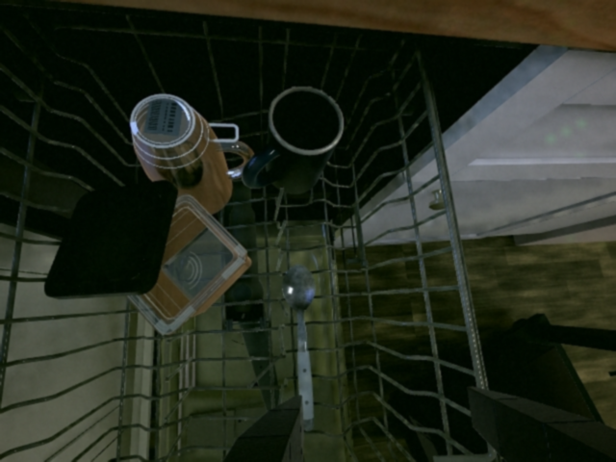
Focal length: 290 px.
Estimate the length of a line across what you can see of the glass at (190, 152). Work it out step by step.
Physical size ≈ 12.3 cm
Edges: (129, 119), (238, 178)
Size in pixels = √((238 − 129)² + (178 − 119)²) = 124 px
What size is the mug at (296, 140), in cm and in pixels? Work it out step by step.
Physical size ≈ 11.9 cm
Edges: (277, 187), (319, 89)
Size in pixels = √((319 − 277)² + (187 − 89)²) = 107 px
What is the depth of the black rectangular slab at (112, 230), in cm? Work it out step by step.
Physical size ≈ 9.9 cm
Edges: (97, 297), (123, 185)
Size in pixels = √((123 − 97)² + (297 − 185)²) = 115 px
Depth = focal length × physical size ÷ size in pixels = 290 × 9.9 ÷ 115 = 25.0 cm
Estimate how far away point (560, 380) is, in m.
0.805
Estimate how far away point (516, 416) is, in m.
0.103
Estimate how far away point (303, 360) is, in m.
0.341
